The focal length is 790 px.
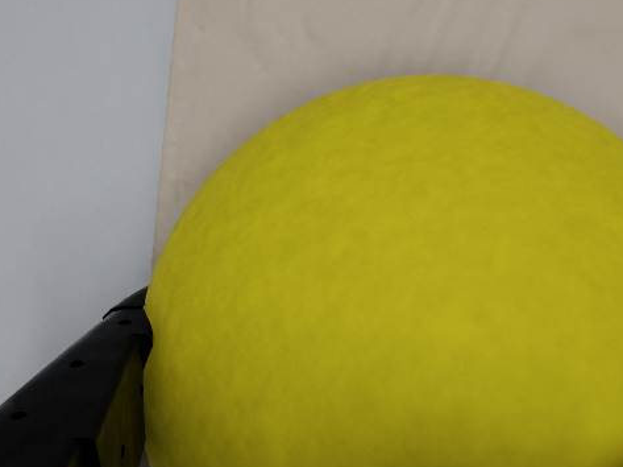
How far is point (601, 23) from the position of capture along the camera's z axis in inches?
5.27

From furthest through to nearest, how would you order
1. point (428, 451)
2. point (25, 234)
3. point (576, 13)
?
1. point (25, 234)
2. point (576, 13)
3. point (428, 451)

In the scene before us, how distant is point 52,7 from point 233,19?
0.044 meters

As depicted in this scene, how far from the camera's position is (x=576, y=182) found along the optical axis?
0.088 meters

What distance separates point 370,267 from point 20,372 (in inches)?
3.93

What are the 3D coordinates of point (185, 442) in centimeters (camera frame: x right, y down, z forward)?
(-1.5, 2.4, 9.2)

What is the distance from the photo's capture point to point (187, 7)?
0.145 m

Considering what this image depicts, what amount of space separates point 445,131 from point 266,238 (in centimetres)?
2.4

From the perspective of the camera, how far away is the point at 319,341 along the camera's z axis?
83 millimetres

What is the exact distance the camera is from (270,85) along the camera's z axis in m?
0.141

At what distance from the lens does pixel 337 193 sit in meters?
0.089

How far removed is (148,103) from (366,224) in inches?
3.35

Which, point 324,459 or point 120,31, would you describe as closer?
point 324,459

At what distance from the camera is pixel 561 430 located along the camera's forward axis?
0.261 ft

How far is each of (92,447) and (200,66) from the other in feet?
0.270

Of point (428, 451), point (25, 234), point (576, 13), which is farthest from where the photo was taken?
point (25, 234)

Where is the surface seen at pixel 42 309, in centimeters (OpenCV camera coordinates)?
(-5.3, 1.5, 15.7)

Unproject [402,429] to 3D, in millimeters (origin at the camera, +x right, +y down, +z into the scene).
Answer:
(9, 20, 80)

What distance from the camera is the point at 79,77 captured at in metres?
0.160

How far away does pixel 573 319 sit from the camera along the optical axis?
0.081m

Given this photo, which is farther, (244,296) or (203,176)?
(203,176)

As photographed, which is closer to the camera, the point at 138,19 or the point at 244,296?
the point at 244,296

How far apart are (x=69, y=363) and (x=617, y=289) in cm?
6.2
